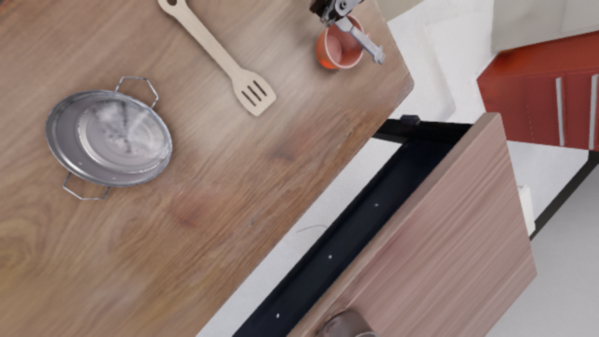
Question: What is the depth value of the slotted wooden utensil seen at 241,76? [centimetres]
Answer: Around 23.5 cm.

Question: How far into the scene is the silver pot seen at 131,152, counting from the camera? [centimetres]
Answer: Around 22.5 cm.

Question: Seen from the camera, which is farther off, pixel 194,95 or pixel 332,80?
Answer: Pixel 332,80.

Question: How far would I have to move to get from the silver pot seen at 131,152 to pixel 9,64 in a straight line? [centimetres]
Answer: Around 11.4 cm.

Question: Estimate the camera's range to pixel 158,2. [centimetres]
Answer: Around 19.2 cm.

